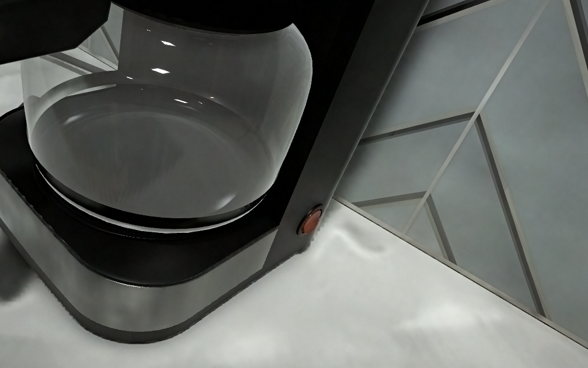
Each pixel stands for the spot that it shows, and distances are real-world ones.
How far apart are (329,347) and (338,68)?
0.146m

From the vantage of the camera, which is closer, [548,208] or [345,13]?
[345,13]

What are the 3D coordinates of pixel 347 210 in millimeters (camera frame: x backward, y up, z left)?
(-349, -19, -38)

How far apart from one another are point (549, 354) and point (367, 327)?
0.121m

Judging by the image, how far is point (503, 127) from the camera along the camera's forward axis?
28.0cm

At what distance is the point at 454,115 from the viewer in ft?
0.950

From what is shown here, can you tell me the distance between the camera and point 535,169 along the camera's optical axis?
0.282 m

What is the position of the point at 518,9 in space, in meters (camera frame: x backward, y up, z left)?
(-0.250, 0.090, -0.116)

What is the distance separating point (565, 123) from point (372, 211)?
0.135 meters

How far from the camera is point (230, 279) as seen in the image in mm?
241

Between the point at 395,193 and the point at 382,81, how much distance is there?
0.393ft

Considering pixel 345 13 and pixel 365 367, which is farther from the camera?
pixel 365 367

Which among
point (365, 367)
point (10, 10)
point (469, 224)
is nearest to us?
point (10, 10)

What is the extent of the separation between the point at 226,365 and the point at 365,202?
160mm

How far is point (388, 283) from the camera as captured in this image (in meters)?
0.305

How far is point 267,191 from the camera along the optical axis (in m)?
0.234

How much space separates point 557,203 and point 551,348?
0.308 feet

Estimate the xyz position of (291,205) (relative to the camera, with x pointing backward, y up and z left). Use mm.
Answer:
(-243, -10, 1)

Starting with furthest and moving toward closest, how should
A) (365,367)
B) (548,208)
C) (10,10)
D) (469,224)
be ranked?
(469,224)
(548,208)
(365,367)
(10,10)

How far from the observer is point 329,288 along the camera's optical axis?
28.8 cm

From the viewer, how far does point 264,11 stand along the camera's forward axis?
0.192 meters

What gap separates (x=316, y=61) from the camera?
246mm

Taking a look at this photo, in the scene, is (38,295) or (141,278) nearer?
(141,278)
